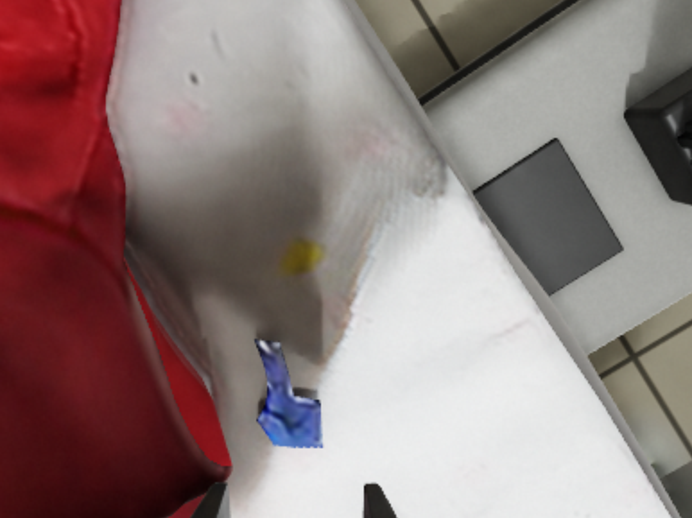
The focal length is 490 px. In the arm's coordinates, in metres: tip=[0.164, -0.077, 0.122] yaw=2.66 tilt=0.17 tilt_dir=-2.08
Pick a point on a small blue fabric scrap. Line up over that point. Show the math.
Small blue fabric scrap: pixel (294, 427)
Where the gripper would land: (299, 428)
Gap right in the image ≈ -0.001 m
Gap up in the image ≈ 0.000 m
Image right, in the arm's axes = (cos(yaw), sin(yaw)) = (cos(2.66), sin(2.66)) = (-0.886, 0.463)
Image up, in the arm's axes = (-sin(yaw), cos(yaw)) = (-0.463, -0.886)
Move = gap right × image right + gap up × image up = -0.001 × (-0.886, 0.463) + 0.000 × (-0.463, -0.886) = (0.001, 0.000) m
New position = tip + move = (0.164, -0.077) + (0.001, 0.000) = (0.165, -0.077) m
Length of the move = √(0.001² + 0.000²) = 0.001 m
Lined up before the move (within 0.02 m)? 0.001 < 0.02, so yes
